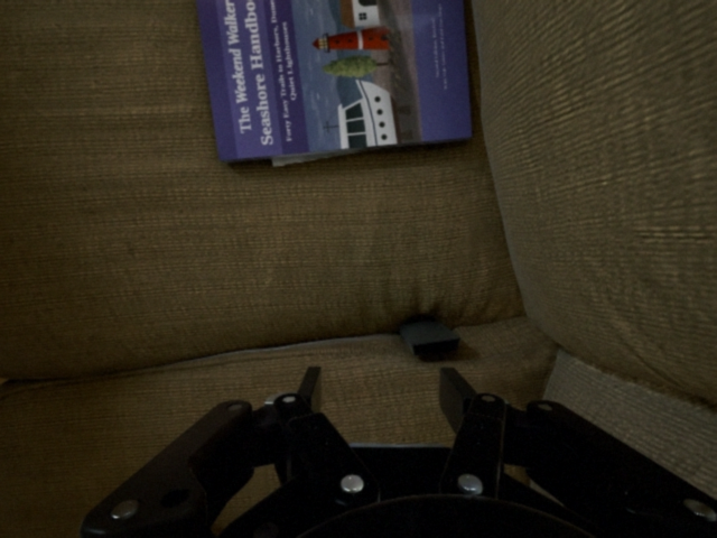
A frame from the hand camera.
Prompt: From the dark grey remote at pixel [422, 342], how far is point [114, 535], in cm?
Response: I get 25.8 cm.

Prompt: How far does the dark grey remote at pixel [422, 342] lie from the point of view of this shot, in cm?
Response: Its depth is about 29.7 cm.

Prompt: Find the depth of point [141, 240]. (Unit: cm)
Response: It's roughly 30.8 cm from the lens.

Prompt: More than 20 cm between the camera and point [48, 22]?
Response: Yep.

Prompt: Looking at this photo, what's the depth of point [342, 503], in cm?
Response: Roughly 6.6 cm from the viewpoint.

